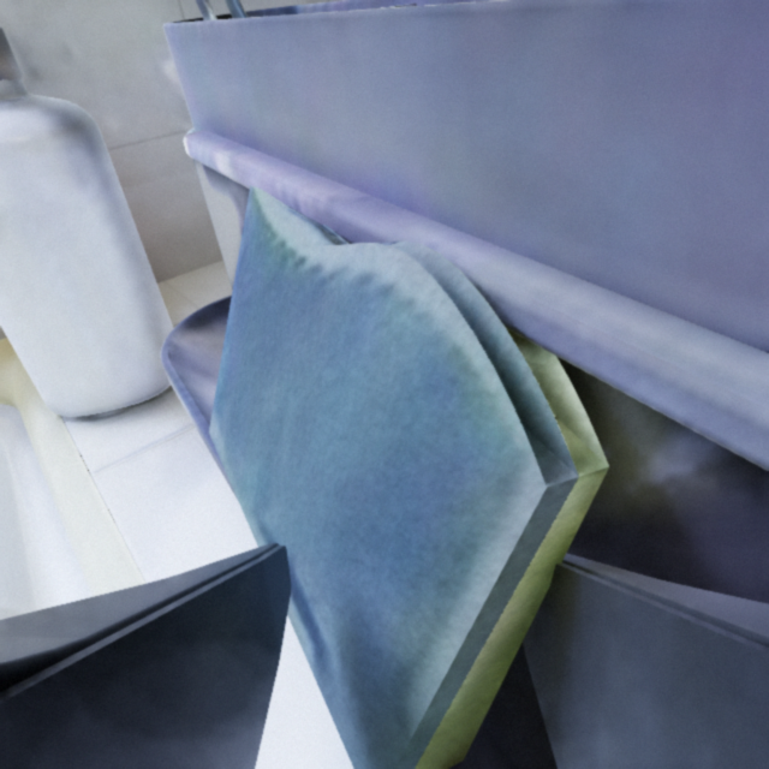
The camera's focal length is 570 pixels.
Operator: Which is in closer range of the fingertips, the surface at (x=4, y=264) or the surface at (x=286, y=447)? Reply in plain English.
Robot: The surface at (x=286, y=447).
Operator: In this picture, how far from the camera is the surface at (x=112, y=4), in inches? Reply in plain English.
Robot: The camera is 13.0 inches from the surface at (x=112, y=4).
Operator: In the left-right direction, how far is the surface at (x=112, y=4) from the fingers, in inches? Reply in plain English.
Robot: From here, 6.4 inches to the left.
